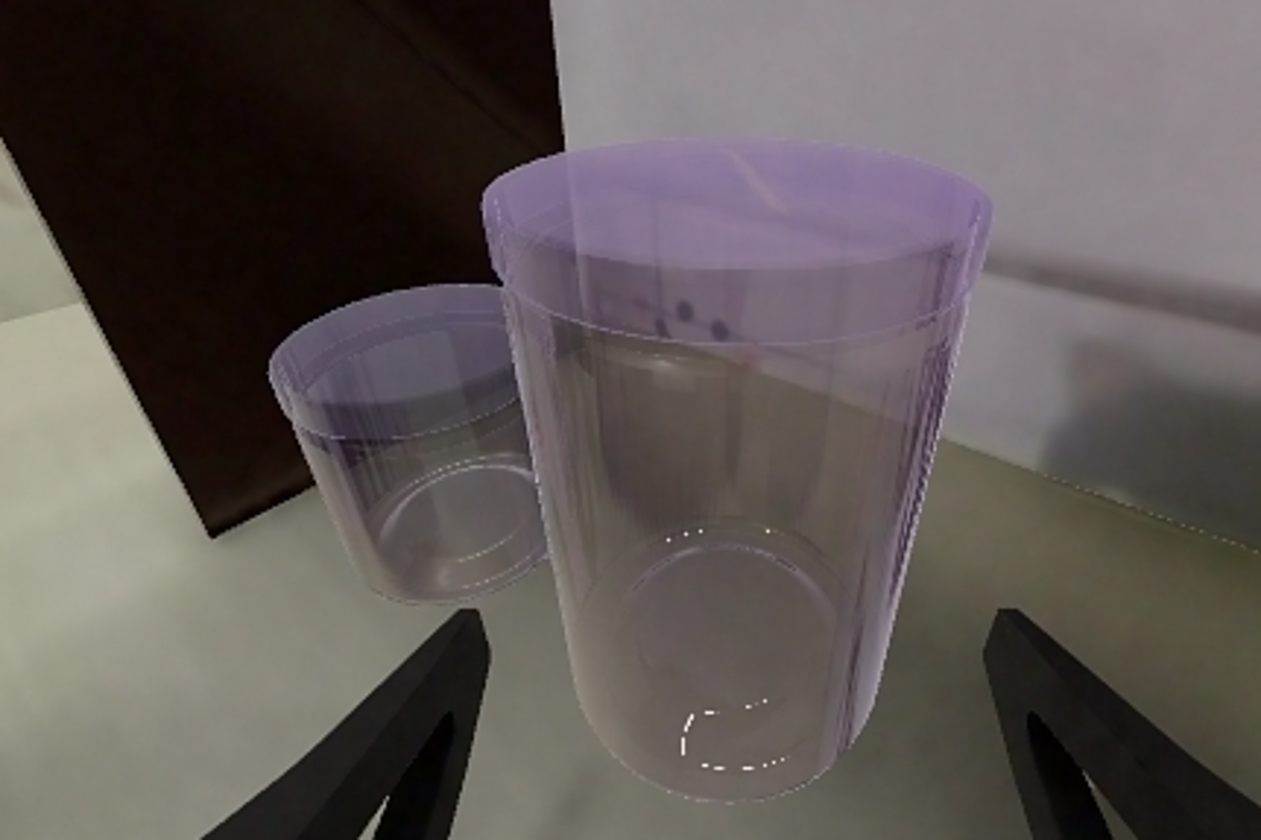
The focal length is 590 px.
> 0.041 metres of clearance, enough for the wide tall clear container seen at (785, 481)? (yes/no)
no
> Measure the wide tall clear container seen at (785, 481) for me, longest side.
approximately 0.15 metres
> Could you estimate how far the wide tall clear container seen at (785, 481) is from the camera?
approximately 0.10 metres
